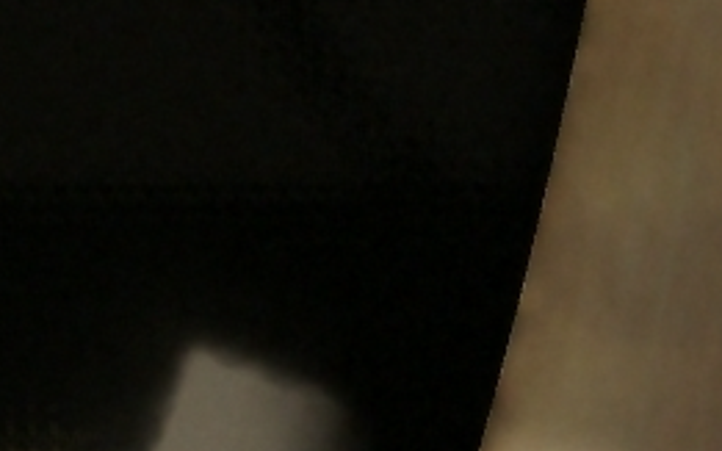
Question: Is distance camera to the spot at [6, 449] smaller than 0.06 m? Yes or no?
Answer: no

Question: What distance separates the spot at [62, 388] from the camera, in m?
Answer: The camera is 0.108 m from the spot at [62, 388].

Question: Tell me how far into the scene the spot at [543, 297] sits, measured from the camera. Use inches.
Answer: Maybe 3.9 in.

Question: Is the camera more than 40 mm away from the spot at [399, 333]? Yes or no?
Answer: yes

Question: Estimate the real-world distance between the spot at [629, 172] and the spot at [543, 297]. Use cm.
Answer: Around 0.8 cm, point to point.

